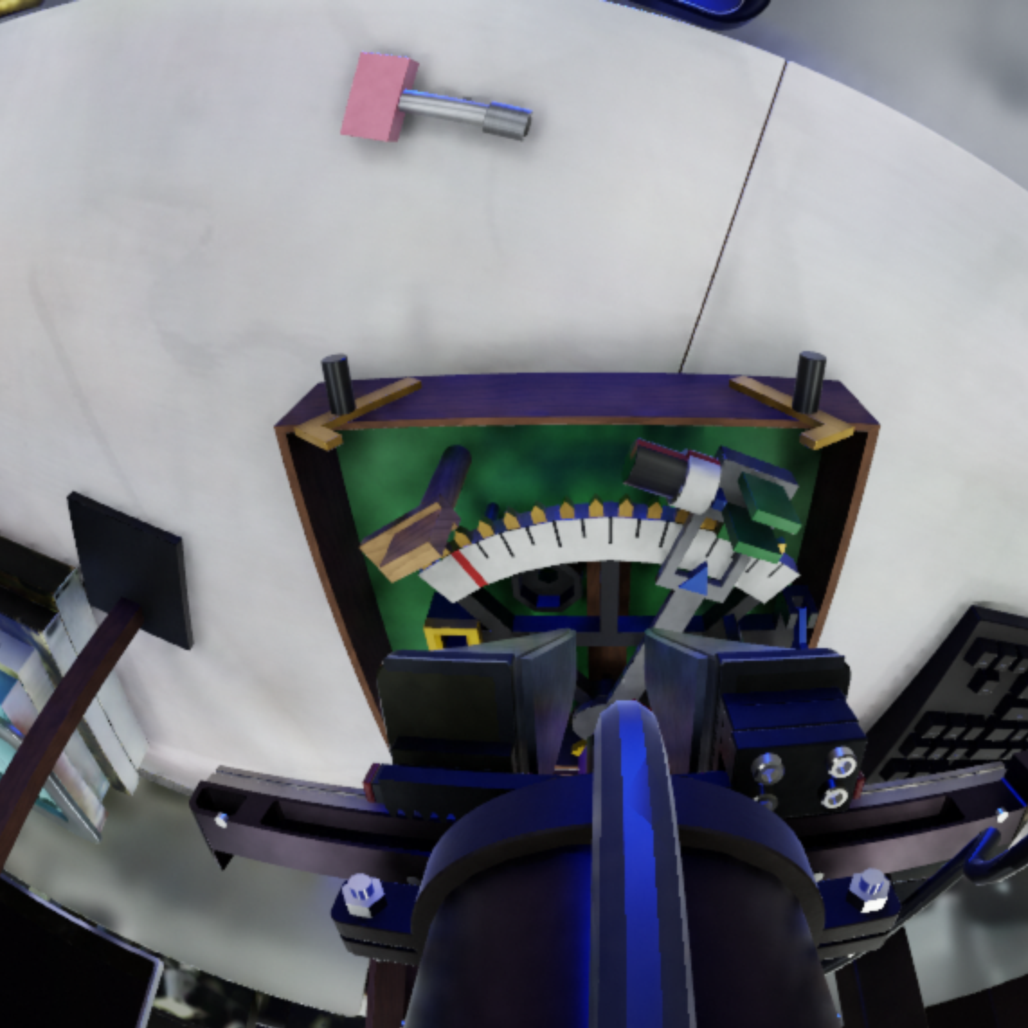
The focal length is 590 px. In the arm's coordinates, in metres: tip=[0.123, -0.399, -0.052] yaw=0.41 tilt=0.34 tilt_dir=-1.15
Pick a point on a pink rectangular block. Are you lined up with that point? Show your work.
Pink rectangular block: pixel (366, 110)
Where the gripper would land: (608, 561)
Error right in the picture ≈ -0.080 m
Error up in the picture ≈ 0.156 m
Picture right, in the arm's axes = (cos(yaw), sin(yaw)) = (cos(0.41), sin(0.41)) = (0.917, 0.399)
Picture up, in the arm's axes = (-sin(yaw), cos(yaw)) = (-0.399, 0.917)
Move = error right × picture right + error up × picture up = -0.080 × (0.917, 0.399) + 0.156 × (-0.399, 0.917) = (-0.136, 0.111) m
Goal = tip + move = (0.123, -0.399) + (-0.136, 0.111) = (-0.013, -0.288) m
Distance to move = √((-0.136)² + 0.111²) = 0.176 m
Lined up (within 0.02 m)? 0.176 ≥ 0.02, so no
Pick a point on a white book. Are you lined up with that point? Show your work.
White book: pixel (17, 663)
Where the gripper would land: (608, 561)
Error right in the picture ≈ -0.371 m
Error up in the picture ≈ -0.078 m
Picture right, in the arm's axes = (cos(yaw), sin(yaw)) = (cos(0.41), sin(0.41)) = (0.917, 0.399)
Picture up, in the arm's axes = (-sin(yaw), cos(yaw)) = (-0.399, 0.917)
Move = error right × picture right + error up × picture up = -0.371 × (0.917, 0.399) + (-0.078) × (-0.399, 0.917) = (-0.309, -0.220) m
Goal = tip + move = (0.123, -0.399) + (-0.309, -0.220) = (-0.186, -0.619) m
Distance to move = √((-0.309)² + (-0.220)²) = 0.379 m
Lined up (within 0.02 m)? 0.379 ≥ 0.02, so no
